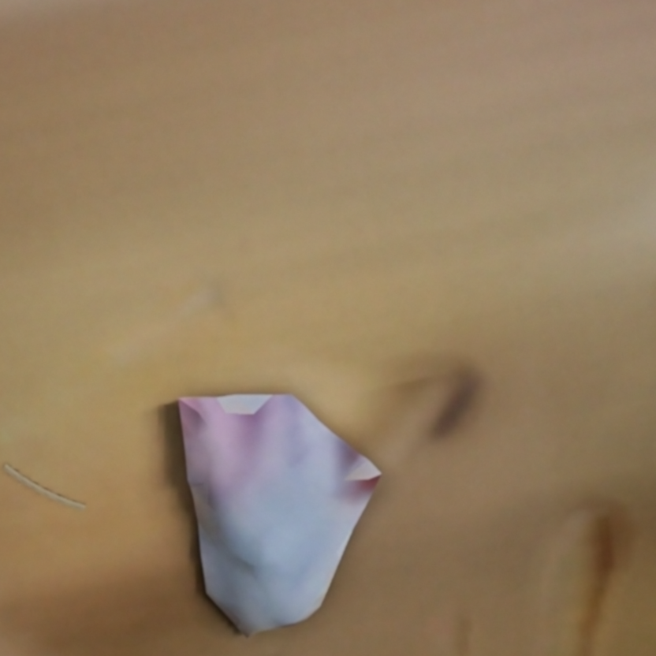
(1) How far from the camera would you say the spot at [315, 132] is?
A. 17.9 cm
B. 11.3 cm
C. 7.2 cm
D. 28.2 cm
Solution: B. 11.3 cm
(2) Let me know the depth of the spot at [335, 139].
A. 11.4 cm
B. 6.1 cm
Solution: A. 11.4 cm
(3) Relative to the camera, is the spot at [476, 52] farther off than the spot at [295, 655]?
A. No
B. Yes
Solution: A. No
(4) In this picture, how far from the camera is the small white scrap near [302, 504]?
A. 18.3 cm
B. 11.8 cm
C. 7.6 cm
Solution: B. 11.8 cm
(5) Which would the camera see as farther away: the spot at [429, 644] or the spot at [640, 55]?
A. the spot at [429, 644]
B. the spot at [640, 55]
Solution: A. the spot at [429, 644]
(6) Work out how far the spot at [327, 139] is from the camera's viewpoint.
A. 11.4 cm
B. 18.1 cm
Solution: A. 11.4 cm
